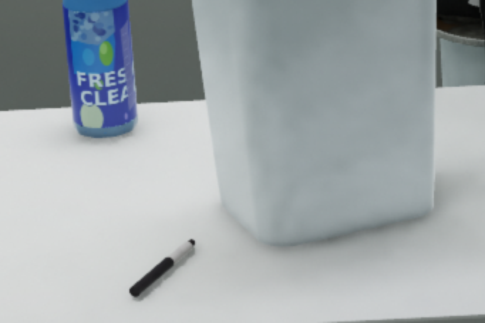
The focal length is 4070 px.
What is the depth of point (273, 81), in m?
4.10
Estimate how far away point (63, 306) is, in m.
4.08
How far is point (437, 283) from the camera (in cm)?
407.3
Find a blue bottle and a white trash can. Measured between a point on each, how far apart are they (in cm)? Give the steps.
Blue bottle: pixel (111, 57), depth ≈ 444.5 cm
White trash can: pixel (354, 2), depth ≈ 410.6 cm
Difference in the image plane ≈ 26.0 cm
Depth difference = 444.5 - 410.6 = 33.9 cm
Straight-line distance = √(difference in the image plane² + depth difference²) = √(26.0² + 33.9²) = 42.7 cm
